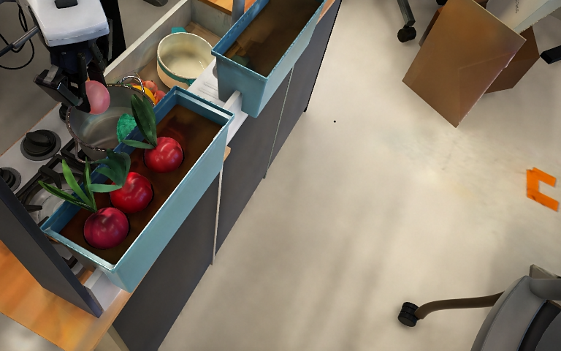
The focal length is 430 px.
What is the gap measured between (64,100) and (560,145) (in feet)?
6.04

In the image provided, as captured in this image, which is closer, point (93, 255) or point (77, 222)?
point (93, 255)

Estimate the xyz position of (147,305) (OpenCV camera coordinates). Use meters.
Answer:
(-0.240, 0.235, 0.786)

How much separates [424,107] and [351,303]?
2.869 ft

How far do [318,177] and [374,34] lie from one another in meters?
0.83

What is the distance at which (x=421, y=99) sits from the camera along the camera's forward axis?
1.75 meters

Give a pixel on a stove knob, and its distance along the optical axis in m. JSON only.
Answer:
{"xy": [33, 140], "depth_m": 0.672}

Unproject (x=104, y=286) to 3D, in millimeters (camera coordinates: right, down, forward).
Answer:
(-222, 139, 547)

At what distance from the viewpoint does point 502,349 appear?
31.02 inches

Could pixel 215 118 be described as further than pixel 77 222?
Yes

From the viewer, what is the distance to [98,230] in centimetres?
48.0

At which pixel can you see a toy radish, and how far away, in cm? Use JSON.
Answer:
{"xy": [98, 233], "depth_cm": 48.0}

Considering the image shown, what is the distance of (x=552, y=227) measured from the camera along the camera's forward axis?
152.2cm

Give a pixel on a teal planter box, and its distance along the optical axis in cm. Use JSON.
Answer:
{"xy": [247, 63], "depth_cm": 68.7}

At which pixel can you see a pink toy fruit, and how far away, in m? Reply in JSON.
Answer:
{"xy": [94, 95], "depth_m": 0.611}

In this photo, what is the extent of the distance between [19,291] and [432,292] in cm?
110.7

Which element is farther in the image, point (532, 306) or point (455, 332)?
point (455, 332)

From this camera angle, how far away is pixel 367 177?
4.918 feet

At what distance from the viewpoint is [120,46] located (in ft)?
4.11

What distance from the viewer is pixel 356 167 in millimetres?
1514

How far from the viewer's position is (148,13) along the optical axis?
1741 millimetres
